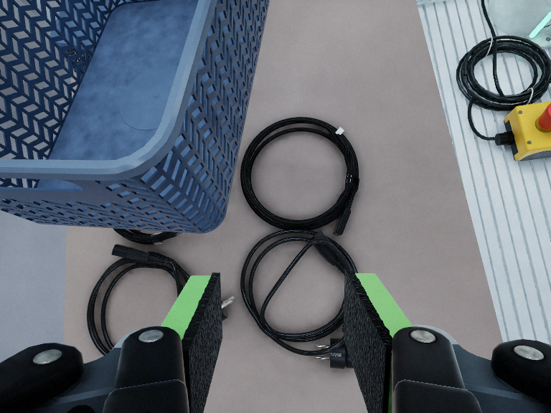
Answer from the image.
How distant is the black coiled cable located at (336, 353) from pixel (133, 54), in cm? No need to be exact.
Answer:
My estimate is 41 cm.
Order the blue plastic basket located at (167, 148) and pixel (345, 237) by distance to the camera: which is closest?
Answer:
The blue plastic basket located at (167, 148), I think.
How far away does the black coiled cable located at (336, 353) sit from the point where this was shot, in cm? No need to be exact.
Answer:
The camera is 48 cm from the black coiled cable located at (336, 353).
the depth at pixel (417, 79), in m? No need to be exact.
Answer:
It's 0.60 m away.
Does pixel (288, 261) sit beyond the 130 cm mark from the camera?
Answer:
nope
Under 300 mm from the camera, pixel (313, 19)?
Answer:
nope
